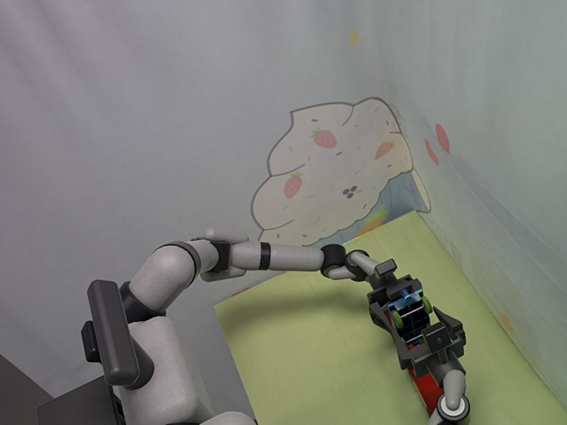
[request] What's the camera's distance to pixel (174, 242)?
1) 1.8 metres
2) 1.2 metres
[reply] 2
[request] If I'm looking through this camera, how far away is pixel (161, 271)?
1) 1.1 metres
2) 0.5 metres
3) 2.3 metres
4) 4.8 metres
[reply] 1
[request] distance camera pixel (404, 305)
1) 2.0 metres
2) 3.3 metres
3) 1.3 metres
[reply] 3
[request] Report the point-to-point distance between pixel (174, 242) and pixel (438, 253).
1) 0.4 metres
2) 0.1 metres
3) 0.8 metres
4) 0.2 metres
[reply] 3
[request] Determine whether pixel (438, 253) is located at a distance greater than 3 metres from the camera.
1) No
2) Yes
[reply] 1
[request] How far are pixel (161, 271) and pixel (404, 305) from each other?
1) 1.0 metres
2) 2.1 metres
3) 0.5 metres
[reply] 3
[request] Along the viewing direction, how far away is pixel (235, 343)?
1) 1.7 metres
2) 2.7 metres
3) 4.3 metres
[reply] 1
